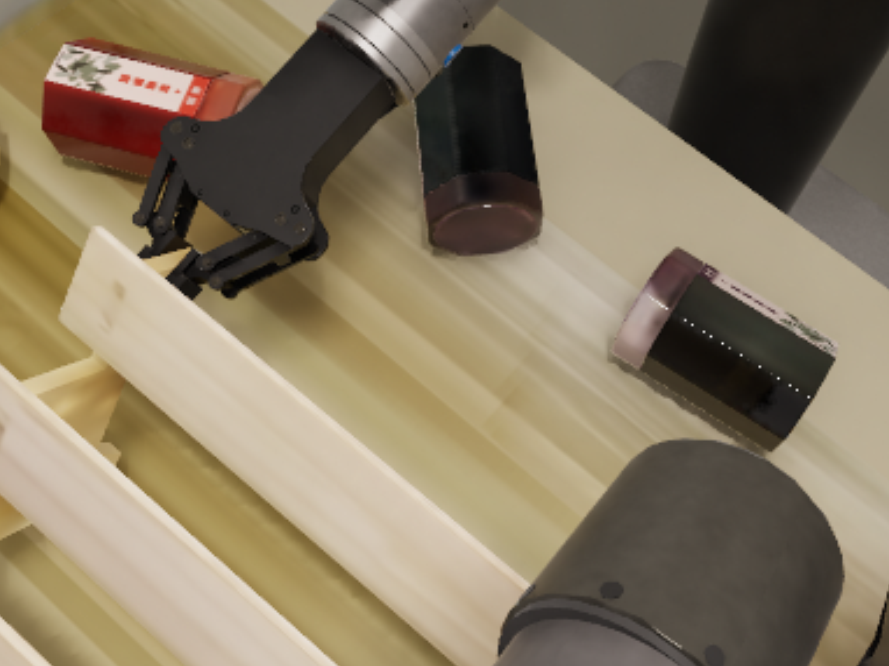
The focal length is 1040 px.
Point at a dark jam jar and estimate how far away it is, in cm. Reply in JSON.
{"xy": [482, 108], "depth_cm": 62.4}
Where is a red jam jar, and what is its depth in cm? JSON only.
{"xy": [103, 89], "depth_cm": 60.6}
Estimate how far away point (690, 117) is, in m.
0.804
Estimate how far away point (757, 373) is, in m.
0.574
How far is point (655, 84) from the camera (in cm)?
132.0
